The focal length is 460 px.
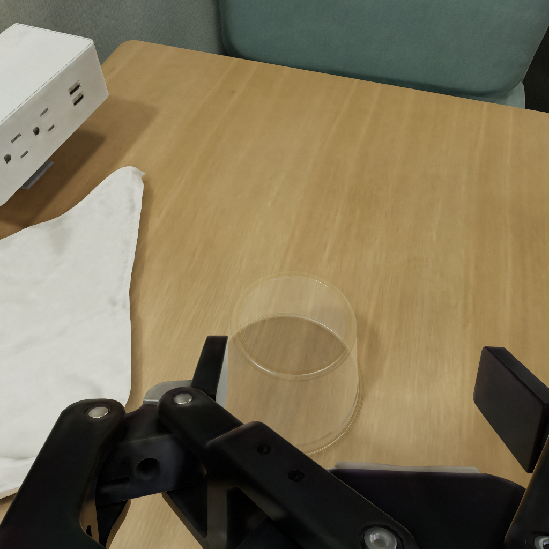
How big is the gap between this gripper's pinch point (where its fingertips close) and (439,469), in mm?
77

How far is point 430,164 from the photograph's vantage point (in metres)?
0.390

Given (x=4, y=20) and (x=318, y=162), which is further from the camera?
(x=4, y=20)

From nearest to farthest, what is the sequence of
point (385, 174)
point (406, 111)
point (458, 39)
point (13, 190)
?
point (13, 190) → point (385, 174) → point (406, 111) → point (458, 39)

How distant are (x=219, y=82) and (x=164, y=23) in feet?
1.253

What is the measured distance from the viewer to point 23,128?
29.1 cm

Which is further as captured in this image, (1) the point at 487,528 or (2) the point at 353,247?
(2) the point at 353,247

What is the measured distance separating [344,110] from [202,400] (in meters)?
0.382

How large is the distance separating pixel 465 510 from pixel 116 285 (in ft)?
0.842

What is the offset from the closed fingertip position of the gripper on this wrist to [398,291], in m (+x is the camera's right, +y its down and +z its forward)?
(0.057, -0.016, 0.142)

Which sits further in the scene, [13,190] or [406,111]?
[406,111]

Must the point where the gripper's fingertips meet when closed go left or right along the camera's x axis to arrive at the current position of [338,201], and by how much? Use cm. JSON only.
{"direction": "right", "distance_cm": 2.3}

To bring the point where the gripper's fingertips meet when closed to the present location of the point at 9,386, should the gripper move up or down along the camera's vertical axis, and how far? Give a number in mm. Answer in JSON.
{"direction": "down", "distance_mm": 35}

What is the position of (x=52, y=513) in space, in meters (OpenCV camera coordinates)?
(-0.036, 0.039, 0.075)

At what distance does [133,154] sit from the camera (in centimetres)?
38.7

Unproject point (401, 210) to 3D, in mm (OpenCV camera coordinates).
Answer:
(99, -50, 358)

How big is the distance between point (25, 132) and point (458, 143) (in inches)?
13.51

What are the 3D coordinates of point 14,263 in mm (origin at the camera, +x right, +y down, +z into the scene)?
(-178, -8, 314)

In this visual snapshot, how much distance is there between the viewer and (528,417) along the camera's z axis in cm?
12.7

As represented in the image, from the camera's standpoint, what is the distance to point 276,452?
3.40 inches

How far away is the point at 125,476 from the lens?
105 millimetres

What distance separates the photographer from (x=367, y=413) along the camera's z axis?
0.860ft

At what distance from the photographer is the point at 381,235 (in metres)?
0.342

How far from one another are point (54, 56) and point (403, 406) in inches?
12.88

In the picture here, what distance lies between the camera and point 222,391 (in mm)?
137

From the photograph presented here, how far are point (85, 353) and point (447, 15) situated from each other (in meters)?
0.837

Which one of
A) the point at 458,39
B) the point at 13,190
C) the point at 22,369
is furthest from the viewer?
the point at 458,39
